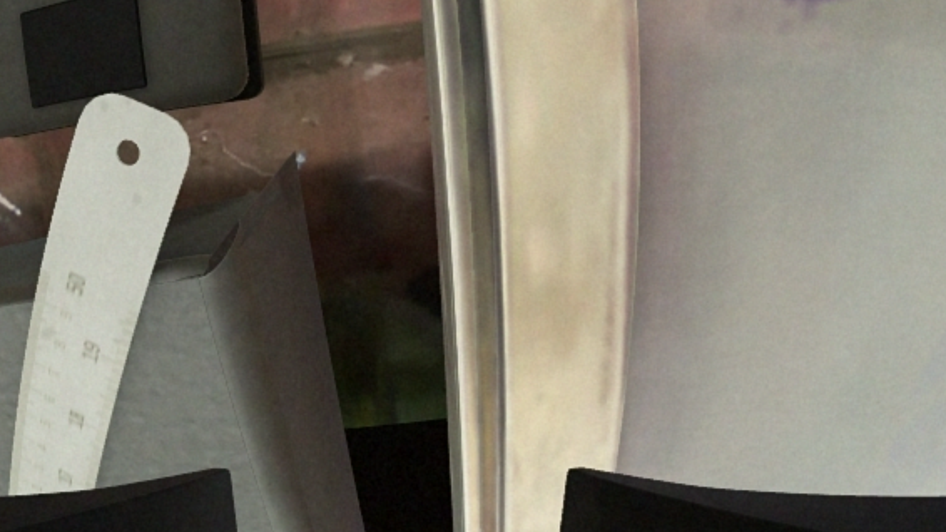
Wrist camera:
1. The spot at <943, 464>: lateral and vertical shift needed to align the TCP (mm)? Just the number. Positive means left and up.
[-231, -57]
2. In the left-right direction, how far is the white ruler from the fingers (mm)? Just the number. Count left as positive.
+72
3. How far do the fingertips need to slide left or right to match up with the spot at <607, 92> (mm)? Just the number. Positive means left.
-39
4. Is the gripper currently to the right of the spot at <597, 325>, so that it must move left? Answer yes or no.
No.
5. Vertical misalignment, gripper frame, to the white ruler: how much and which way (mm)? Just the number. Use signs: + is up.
+39
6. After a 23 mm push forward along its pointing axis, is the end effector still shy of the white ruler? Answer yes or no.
Yes.
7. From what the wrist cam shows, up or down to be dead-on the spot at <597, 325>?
up
